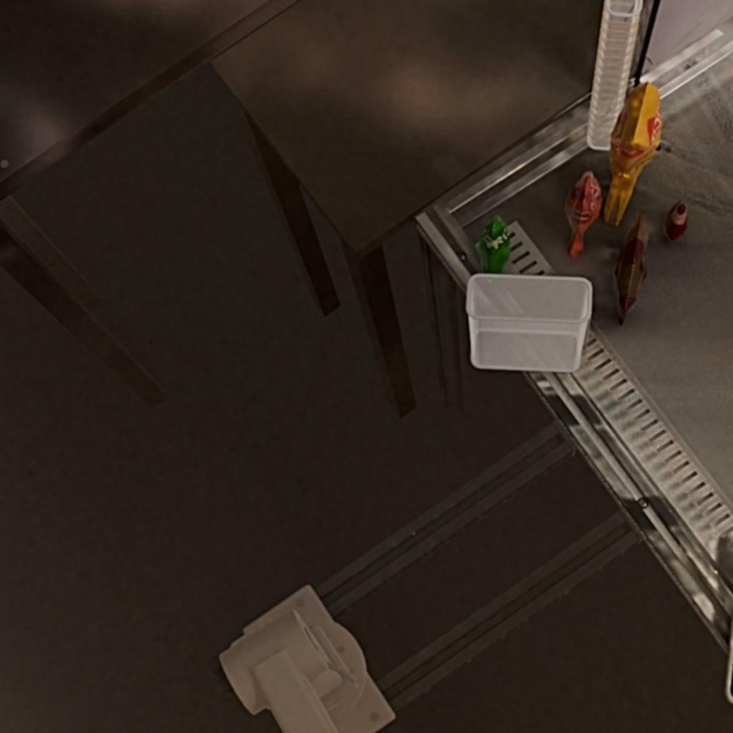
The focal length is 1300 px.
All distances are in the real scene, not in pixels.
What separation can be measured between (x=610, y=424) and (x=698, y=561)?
14.0 centimetres

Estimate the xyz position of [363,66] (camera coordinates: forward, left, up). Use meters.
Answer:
(1.257, 0.002, 0.291)

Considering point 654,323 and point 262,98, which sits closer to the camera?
point 654,323

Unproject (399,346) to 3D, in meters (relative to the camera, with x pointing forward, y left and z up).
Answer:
(1.616, -0.041, 0.025)

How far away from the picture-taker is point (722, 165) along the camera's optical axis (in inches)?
47.30

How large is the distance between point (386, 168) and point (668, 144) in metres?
0.265

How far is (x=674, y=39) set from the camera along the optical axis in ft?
3.950

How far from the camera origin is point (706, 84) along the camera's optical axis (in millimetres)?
1224

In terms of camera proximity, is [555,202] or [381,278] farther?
[381,278]

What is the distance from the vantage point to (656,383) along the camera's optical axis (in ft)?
3.788

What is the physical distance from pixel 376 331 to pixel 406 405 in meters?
0.408

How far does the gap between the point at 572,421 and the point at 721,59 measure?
0.383 metres

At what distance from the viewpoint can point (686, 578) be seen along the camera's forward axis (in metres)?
1.099

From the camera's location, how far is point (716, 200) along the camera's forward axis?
1.194m

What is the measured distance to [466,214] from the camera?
1208 mm

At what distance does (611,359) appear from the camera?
1.160 meters

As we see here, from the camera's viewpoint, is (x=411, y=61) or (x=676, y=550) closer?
(x=676, y=550)
